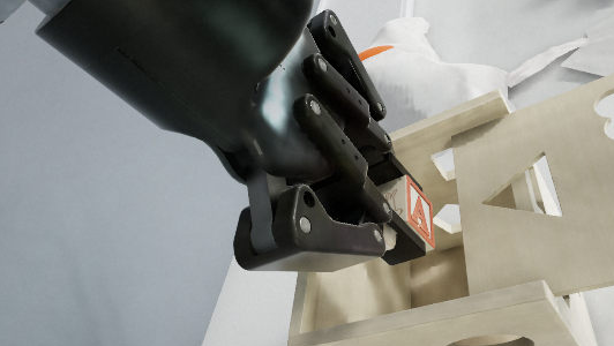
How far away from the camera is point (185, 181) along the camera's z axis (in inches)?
22.12

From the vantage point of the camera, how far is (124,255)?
482mm

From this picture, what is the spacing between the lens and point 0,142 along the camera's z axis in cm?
42.6

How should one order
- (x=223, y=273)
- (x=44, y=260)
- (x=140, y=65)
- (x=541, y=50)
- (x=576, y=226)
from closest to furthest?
(x=140, y=65), (x=576, y=226), (x=44, y=260), (x=541, y=50), (x=223, y=273)

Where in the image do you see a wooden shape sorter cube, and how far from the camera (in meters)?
(494,268), 0.218 meters

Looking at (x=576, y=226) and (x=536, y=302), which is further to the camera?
(x=576, y=226)

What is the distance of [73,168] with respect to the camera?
466 mm

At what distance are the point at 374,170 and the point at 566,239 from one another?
3.81 inches

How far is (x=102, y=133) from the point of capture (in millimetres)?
498

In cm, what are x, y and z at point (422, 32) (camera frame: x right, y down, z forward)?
(15.4, -18.5, 61.0)

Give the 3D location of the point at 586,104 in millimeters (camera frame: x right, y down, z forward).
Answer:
(154, -38, 242)

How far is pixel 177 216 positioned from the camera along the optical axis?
54.1 centimetres

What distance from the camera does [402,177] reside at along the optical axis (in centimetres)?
23.6

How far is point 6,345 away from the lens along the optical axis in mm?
390

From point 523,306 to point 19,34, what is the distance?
481 mm

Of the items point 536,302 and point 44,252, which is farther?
point 44,252

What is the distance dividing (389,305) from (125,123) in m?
0.34

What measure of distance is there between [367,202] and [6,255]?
34.8cm
